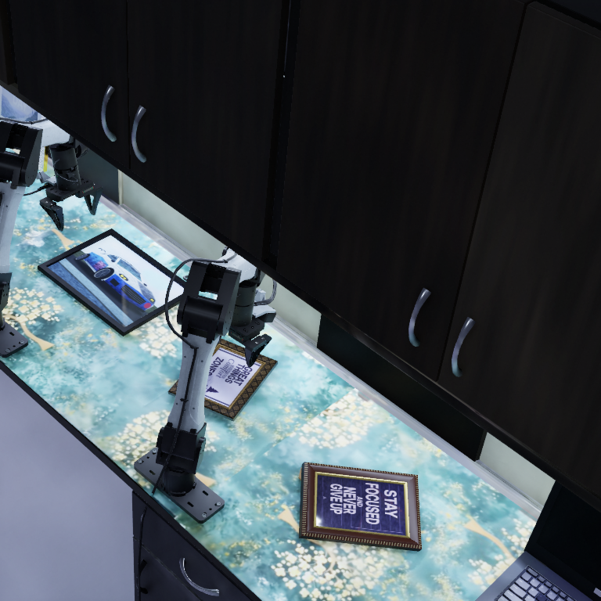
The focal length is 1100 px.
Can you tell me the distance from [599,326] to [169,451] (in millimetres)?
993

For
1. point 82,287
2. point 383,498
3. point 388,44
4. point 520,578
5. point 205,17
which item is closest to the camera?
point 388,44

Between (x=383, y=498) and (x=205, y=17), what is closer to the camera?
(x=205, y=17)

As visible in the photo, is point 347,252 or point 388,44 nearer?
point 388,44

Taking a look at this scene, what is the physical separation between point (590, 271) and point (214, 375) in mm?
1211

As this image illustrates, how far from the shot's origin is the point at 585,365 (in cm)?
143.1

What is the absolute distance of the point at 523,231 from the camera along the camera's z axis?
1405 millimetres

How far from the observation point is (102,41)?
188.7cm

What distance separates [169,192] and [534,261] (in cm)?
76.4

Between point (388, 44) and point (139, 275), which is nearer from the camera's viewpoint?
point (388, 44)

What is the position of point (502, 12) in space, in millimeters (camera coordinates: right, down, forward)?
(234, -334, 1283)

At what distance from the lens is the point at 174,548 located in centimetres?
220.7

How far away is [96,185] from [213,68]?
42.88 inches

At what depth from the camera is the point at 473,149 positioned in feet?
4.61

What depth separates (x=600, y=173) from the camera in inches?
50.54

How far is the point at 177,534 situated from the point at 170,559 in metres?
0.10

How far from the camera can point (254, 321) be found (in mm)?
2360

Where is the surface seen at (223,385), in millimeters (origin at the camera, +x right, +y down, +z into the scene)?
(-168, 185, 2399)

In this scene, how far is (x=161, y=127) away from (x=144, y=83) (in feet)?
0.26

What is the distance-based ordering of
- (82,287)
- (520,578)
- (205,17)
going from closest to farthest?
1. (205,17)
2. (520,578)
3. (82,287)

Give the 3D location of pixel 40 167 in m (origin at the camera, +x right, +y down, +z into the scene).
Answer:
(-0.697, -0.355, 2.954)

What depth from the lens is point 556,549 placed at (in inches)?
81.53

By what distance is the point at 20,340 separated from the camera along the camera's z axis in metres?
2.45
